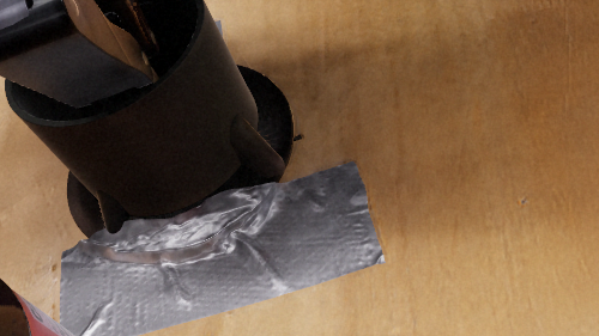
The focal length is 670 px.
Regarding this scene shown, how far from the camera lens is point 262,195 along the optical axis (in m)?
0.262

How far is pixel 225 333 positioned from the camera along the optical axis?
9.25 inches

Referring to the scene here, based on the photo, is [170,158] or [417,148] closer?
[170,158]

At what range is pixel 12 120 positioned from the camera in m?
0.341

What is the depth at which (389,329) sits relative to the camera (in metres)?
0.220

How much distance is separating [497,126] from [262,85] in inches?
4.09

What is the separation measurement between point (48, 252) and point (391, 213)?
14.4cm

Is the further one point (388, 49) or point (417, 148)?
point (388, 49)

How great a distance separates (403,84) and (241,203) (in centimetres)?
8.6

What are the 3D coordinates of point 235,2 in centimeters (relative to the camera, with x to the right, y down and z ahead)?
(-3.4, -8.6, 35.0)

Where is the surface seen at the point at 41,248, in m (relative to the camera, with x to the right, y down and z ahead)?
(-0.109, 0.034, 0.283)

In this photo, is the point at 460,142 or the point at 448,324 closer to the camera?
the point at 448,324

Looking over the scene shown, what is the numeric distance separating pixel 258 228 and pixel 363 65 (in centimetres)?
9.1

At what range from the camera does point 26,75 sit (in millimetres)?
180

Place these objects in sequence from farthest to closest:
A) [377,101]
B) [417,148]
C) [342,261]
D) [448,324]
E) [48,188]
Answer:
[48,188] → [377,101] → [417,148] → [342,261] → [448,324]

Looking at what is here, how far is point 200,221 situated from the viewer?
259mm

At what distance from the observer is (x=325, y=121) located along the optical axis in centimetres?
28.3

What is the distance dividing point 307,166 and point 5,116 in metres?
0.173

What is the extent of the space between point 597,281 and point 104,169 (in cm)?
17.0

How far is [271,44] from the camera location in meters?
0.322

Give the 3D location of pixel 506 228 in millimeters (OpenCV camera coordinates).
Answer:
(71, 21, 230)

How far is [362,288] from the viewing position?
9.10 inches

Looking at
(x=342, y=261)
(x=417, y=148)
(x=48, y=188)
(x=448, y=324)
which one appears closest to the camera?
(x=448, y=324)
